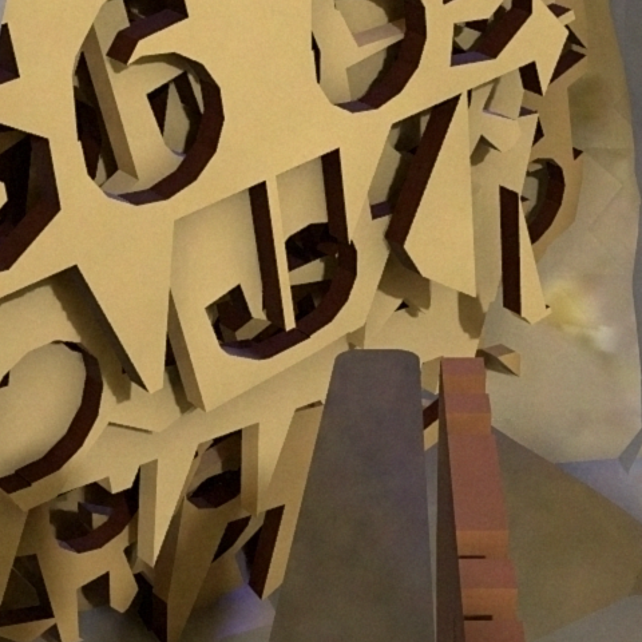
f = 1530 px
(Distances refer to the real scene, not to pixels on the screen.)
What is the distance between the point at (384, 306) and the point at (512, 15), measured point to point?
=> 3.8 cm.
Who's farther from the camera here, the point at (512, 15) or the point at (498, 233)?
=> The point at (498, 233).
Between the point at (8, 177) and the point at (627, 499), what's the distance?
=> 11.1 cm.
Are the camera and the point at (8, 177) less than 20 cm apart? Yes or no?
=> Yes.
